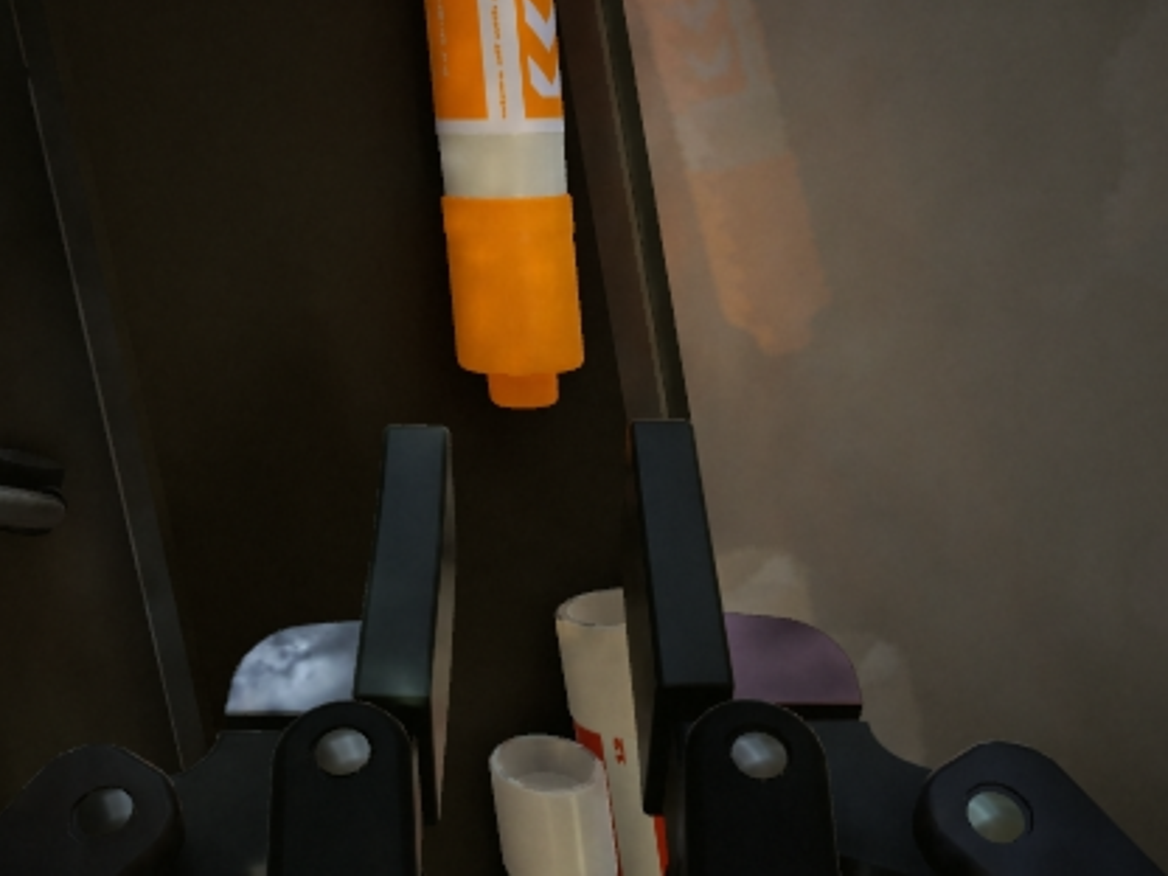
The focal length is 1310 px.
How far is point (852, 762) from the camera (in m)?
0.115
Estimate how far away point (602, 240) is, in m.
0.203
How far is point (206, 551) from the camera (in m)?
0.181
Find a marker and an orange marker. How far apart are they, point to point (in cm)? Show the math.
Marker: pixel (557, 815), depth ≈ 18.7 cm
Orange marker: pixel (489, 40), depth ≈ 17.7 cm
Gap across the image ≈ 10.8 cm
Depth gap = 18.7 - 17.7 = 1.0 cm
Straight-line distance = √(gap across the image² + depth gap²) = √(10.8² + 1.0²) = 10.8 cm
